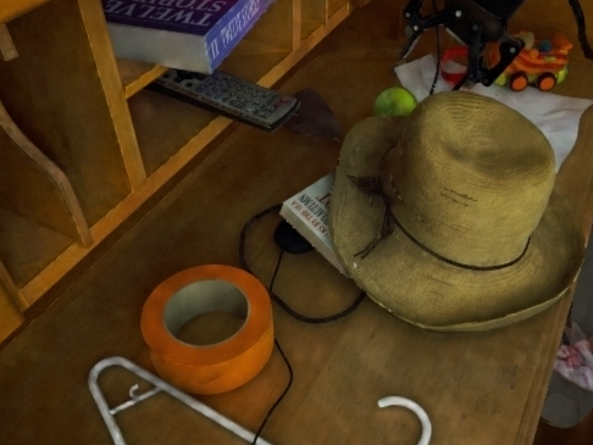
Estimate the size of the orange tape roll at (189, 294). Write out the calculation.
True size: about 11.5 cm
Opposite edges: (148, 349), (271, 308)
Apparent size = sqrt((271 - 148)^2 + (349 - 308)^2) = 130 px
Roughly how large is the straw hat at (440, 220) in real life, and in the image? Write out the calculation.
True size: about 22.1 cm
Opposite edges: (338, 258), (554, 178)
Apparent size = sqrt((554 - 338)^2 + (258 - 178)^2) = 230 px
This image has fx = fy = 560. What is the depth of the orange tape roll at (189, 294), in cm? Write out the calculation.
Depth = focal length * true size / apparent size = 560 * 11.5 / 130 = 49.5 cm
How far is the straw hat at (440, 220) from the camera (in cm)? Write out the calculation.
Depth = focal length * true size / apparent size = 560 * 22.1 / 230 = 53.8 cm
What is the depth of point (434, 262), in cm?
55.3
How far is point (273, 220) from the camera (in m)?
0.669
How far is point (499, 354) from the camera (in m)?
0.539
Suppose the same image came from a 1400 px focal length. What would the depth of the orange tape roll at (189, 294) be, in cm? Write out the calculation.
Depth = focal length * true size / apparent size = 1400 * 11.5 / 130 = 123.8 cm
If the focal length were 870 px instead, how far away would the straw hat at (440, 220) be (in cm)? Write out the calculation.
Depth = focal length * true size / apparent size = 870 * 22.1 / 230 = 83.6 cm
